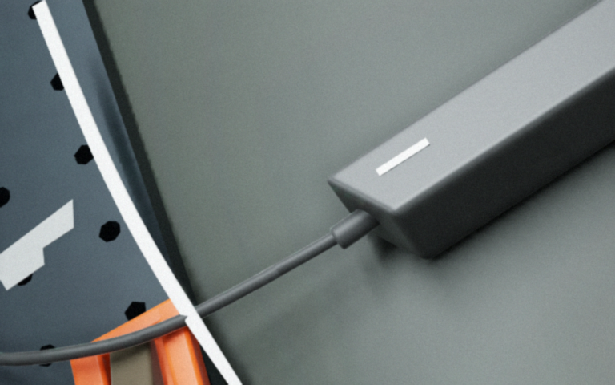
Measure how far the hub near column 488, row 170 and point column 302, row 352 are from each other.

It's about 6.6 centimeters.

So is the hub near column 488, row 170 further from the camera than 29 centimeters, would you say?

Yes

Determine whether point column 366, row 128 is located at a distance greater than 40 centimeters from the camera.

Yes

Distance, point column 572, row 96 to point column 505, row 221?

Roughly 4.0 centimeters.

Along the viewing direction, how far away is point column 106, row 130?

Point column 106, row 130 sits about 65.3 centimeters away.

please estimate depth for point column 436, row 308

The depth is 60.8 centimeters.

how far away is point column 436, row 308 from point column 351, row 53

Roughly 8.0 centimeters in a straight line.

